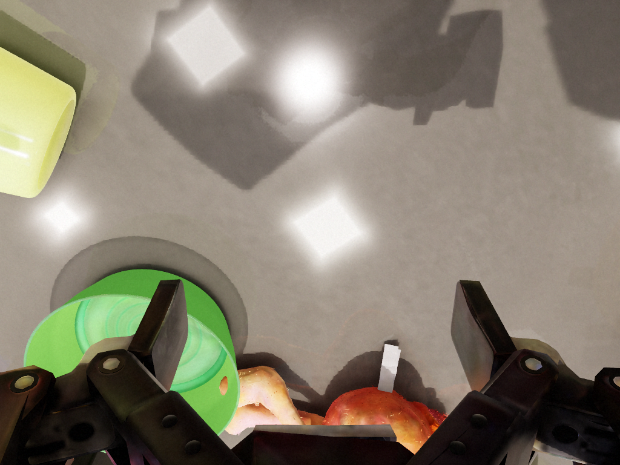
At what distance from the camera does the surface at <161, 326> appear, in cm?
The surface at <161, 326> is at a depth of 15.1 centimetres.
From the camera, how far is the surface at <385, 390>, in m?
The range from the camera to the surface at <385, 390> is 0.344 metres.
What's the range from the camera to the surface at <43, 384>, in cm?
The camera is separated from the surface at <43, 384> by 12.6 centimetres.
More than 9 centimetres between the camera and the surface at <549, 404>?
Yep.
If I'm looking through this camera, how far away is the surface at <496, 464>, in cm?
Measured from the camera, the surface at <496, 464> is 10.6 centimetres away.
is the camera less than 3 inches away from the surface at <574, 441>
Nope.
